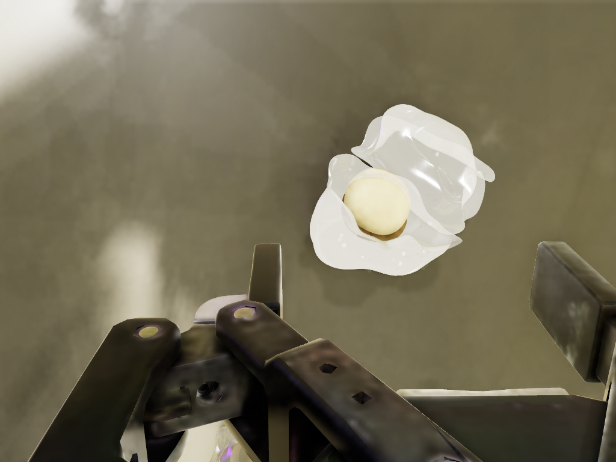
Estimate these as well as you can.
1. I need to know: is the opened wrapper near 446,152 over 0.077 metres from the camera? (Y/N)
Y
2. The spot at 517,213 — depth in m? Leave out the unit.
0.213
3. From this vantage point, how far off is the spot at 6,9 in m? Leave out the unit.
0.183
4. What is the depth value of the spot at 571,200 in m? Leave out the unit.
0.212
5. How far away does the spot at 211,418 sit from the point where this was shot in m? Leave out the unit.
0.118
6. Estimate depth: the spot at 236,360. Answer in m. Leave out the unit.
0.115
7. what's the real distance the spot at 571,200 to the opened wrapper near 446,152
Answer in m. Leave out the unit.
0.059
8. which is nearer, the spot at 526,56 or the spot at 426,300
spot at 526,56
